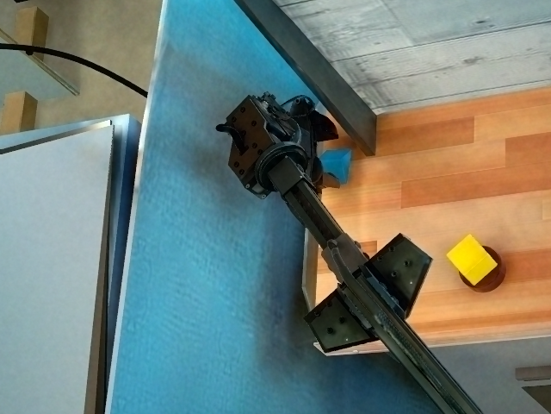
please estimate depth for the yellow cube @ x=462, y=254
1.42 m

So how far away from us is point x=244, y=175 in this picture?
1.36 m

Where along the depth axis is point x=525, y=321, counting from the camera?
1.42 m

